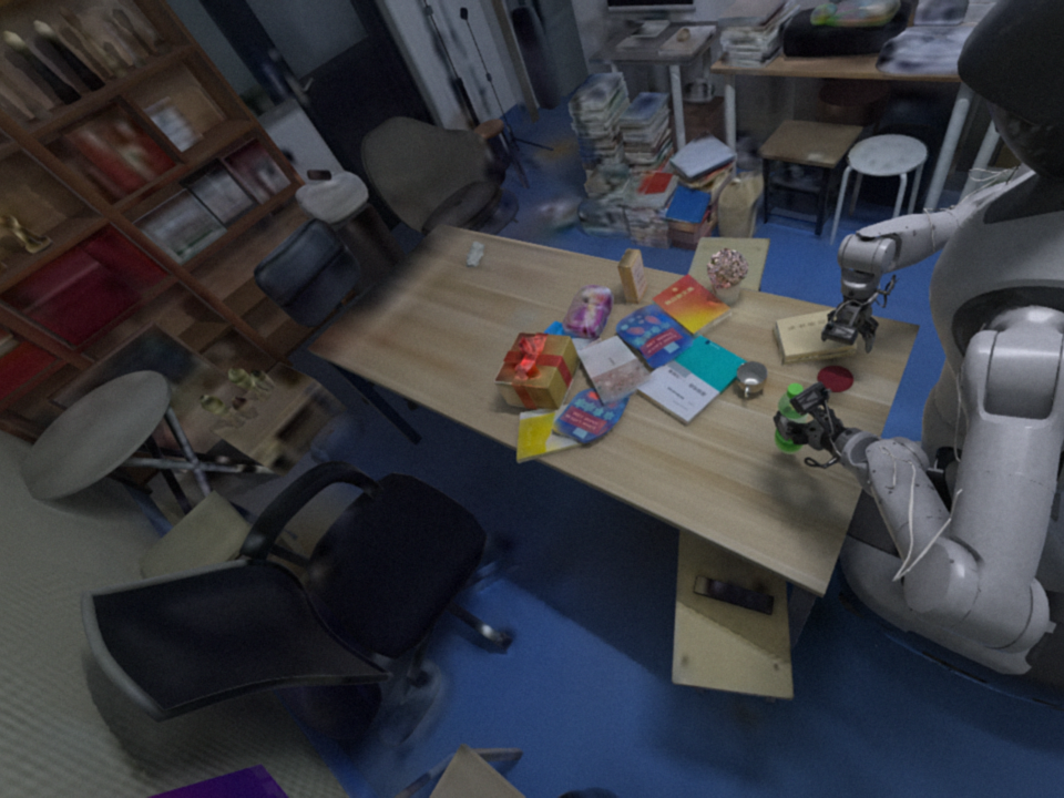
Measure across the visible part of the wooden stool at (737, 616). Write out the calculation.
Physical size ≈ 29.0 cm
Edge pixels: (675, 613), (788, 619)
Size in pixels = √((788 - 675)² + (619 - 613)²) = 113 px
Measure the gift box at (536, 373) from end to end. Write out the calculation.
Physical size ≈ 23.1 cm
Edge pixels: (524, 406), (551, 334)
Size in pixels = √((551 - 524)² + (406 - 334)²) = 77 px
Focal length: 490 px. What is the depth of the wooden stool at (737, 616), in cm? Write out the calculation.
Depth = focal length · physical size / size in pixels = 490 · 29.0 / 113 = 125.8 cm
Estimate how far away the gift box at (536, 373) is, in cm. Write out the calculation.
Depth = focal length · physical size / size in pixels = 490 · 23.1 / 77 = 147.0 cm
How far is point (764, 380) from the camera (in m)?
1.292
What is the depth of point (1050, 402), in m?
0.585
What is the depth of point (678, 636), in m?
1.297
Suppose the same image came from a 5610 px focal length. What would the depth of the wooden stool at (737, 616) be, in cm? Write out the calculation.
Depth = focal length · physical size / size in pixels = 5610 · 29.0 / 113 = 1439.7 cm
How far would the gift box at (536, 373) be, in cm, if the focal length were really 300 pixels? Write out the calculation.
Depth = focal length · physical size / size in pixels = 300 · 23.1 / 77 = 90.0 cm
